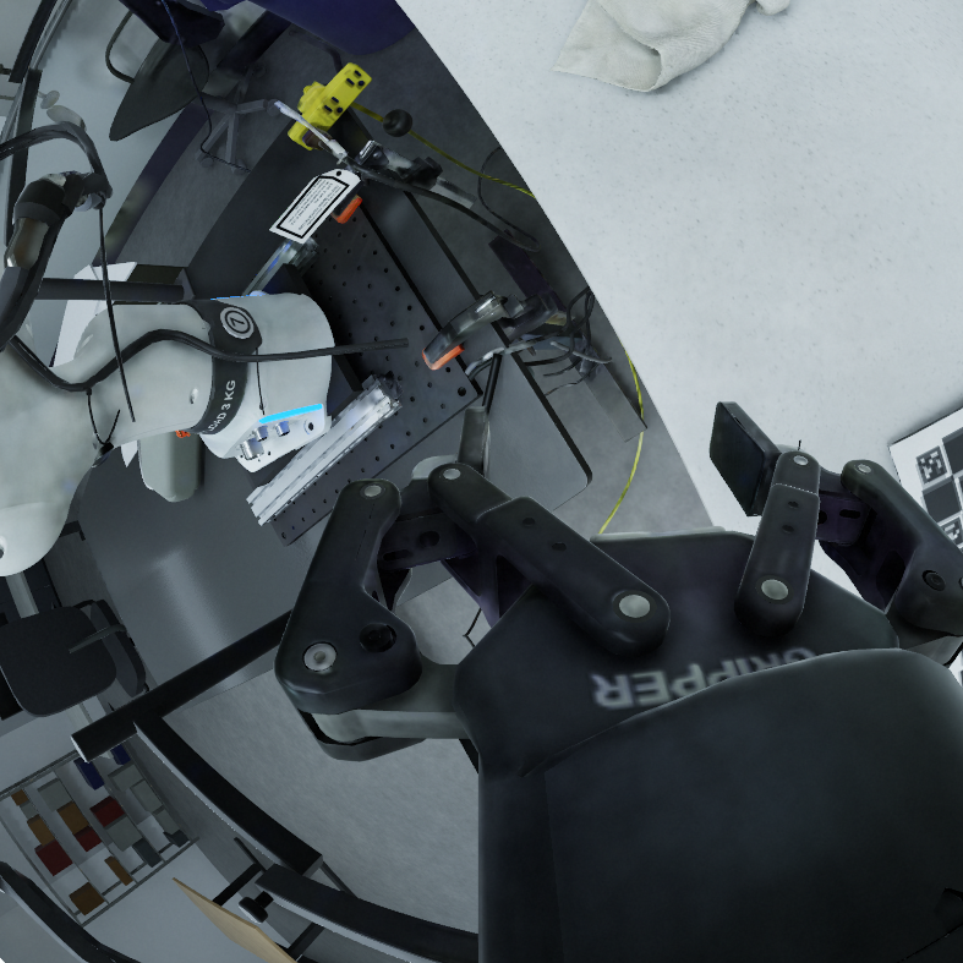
Operator: How far are the pincers' tips from the beige folded fabric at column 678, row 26 (cm)?
Robot: 35.5
Operator: Moving forward 56 cm along where it's aimed, does the hand stay short of the spot at column 376, row 388?
Robot: Nope
Operator: Could you tell me the side and height adjustment to line the gripper up with the spot at column 907, row 480 (cm)?
Robot: right by 26.9, then down by 9.5
Operator: Aligning with the spot at column 620, row 280. Lateral correction? Vertical correction (cm)?
Robot: right by 5.9, then up by 0.4
Operator: Is the spot at column 376, row 388 left or right of the gripper, and by how much (cm)?
Robot: left by 15.5
Operator: How much distance separates the camera from the spot at column 907, row 480 (cm)?
Robot: 30.0
